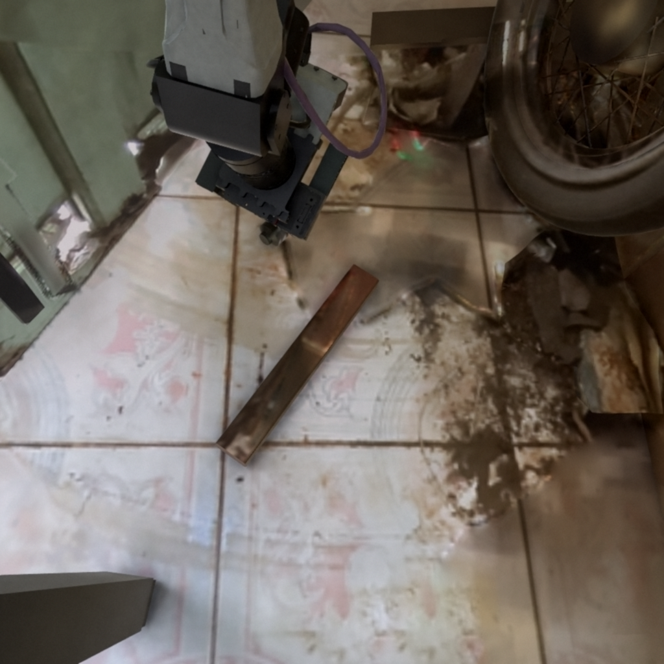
How much further from the lens than the brown bar at pixel (307, 359) is the wheel at pixel (515, 48)?
Options: 11.2cm | 6.1cm | 20.5cm
11.2cm
How much further from the lens than the spot at pixel (87, 625) is the spot at pixel (28, 152)?
Options: 6.4cm | 12.8cm
12.8cm
how far away is the wheel at pixel (515, 48) from the brown bar at pixel (307, 359)
Options: 47.5cm | 33.0cm | 22.9cm | 68.3cm
47.5cm
Give the 3D distance separating the spot at pixel (28, 152) and the spot at pixel (560, 147).
Options: 31.2cm | 54.2cm | 164.2cm | 94.4cm
54.2cm
Which is closer to the camera if you compare the spot at pixel (218, 154) and the spot at pixel (127, 162)?
Options: the spot at pixel (218, 154) | the spot at pixel (127, 162)
the spot at pixel (218, 154)
Could you check if the spot at pixel (301, 102) is closer to the camera than 28cm?
Options: Yes | No
No
From where this photo was taken, how far away is the spot at pixel (560, 147)?
Options: 278.2cm | 132.1cm | 62.7cm | 585.7cm
62.7cm
How far is the spot at pixel (127, 162) to the spot at pixel (150, 164)?
Options: 7.9cm | 4.5cm
4.5cm
